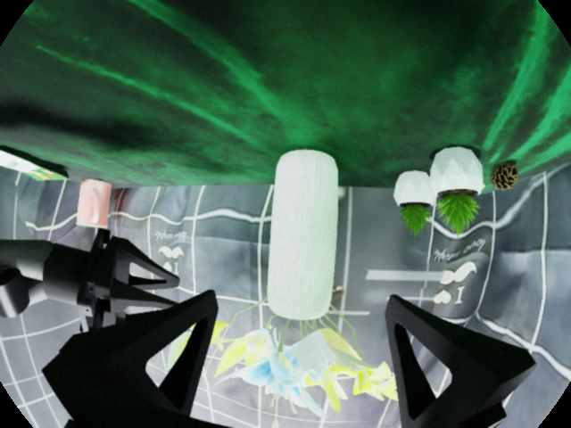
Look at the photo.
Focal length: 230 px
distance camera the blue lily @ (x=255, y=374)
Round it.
about 0.21 m

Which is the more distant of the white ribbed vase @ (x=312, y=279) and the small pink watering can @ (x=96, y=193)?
the small pink watering can

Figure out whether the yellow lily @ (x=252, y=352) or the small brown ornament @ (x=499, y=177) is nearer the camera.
the small brown ornament

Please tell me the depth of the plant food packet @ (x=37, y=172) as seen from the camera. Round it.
about 0.26 m

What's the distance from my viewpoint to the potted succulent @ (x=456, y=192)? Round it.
about 0.18 m

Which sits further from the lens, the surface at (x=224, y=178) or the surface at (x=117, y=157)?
the surface at (x=224, y=178)

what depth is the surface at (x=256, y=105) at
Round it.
about 0.15 m

